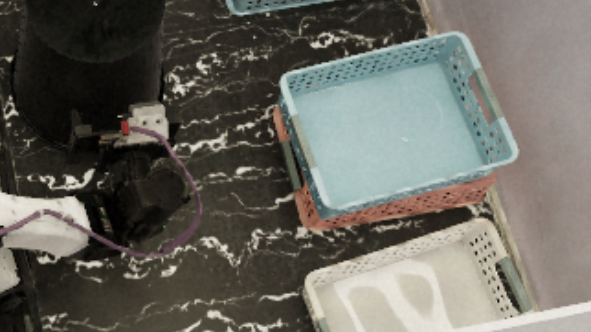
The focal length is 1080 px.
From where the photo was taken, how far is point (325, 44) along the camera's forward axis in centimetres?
175.8

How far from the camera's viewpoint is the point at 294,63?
1.735m

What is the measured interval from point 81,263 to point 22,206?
360 mm

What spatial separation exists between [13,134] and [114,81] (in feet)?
0.844

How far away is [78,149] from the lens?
1.392m

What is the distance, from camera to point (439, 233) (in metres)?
1.597

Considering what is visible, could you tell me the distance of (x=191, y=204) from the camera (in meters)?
1.618

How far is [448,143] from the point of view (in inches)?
64.88

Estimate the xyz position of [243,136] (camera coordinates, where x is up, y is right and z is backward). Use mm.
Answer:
(45, -80, -1673)

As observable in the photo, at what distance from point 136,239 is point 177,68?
1.263 ft

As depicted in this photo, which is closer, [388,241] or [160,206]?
[160,206]

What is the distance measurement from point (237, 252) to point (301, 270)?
0.098m

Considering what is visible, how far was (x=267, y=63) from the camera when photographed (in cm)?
172.4

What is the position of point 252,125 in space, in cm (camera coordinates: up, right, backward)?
(6.2, -6.6, -168.3)

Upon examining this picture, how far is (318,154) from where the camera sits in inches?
62.85

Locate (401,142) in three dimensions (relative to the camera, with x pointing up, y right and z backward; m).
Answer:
(0.036, 0.154, -1.632)

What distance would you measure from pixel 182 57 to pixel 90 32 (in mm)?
329

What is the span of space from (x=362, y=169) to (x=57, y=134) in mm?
448

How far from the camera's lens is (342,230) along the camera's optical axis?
1.656 m
